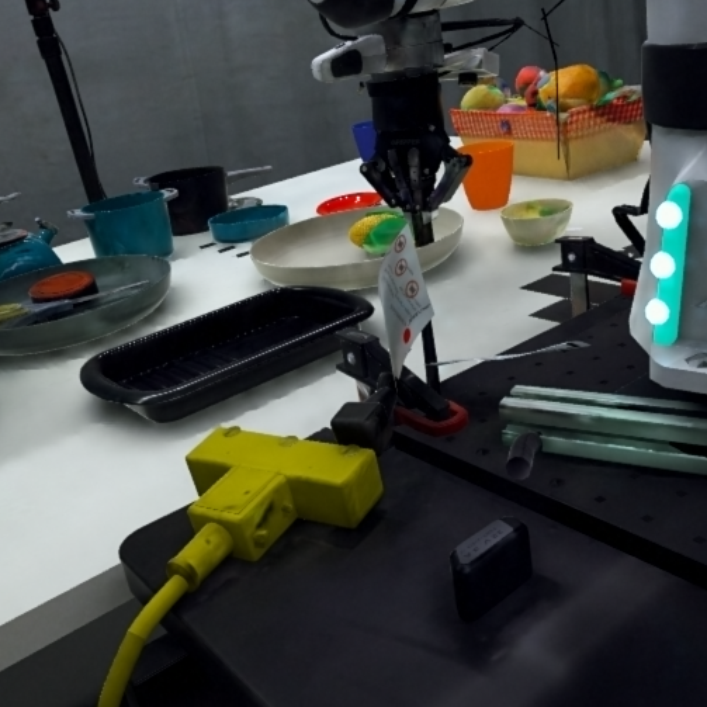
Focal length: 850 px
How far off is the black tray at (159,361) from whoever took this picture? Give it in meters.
The black tray at (159,361) appears at a camera distance of 0.779 m.
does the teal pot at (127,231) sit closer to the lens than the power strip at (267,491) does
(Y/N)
N
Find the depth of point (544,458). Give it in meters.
Point (544,458) has a depth from the camera of 0.434 m.
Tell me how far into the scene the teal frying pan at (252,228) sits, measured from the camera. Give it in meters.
The distance between the camera and the teal frying pan at (252,228) comes out to 1.169 m.
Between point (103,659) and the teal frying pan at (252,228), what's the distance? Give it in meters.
Between point (103,659) and the teal frying pan at (252,228), the distance is 0.913 m.
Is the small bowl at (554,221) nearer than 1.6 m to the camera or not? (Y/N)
Y
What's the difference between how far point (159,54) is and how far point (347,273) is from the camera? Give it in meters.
The depth of point (159,54) exceeds that of point (347,273) by 0.807 m.
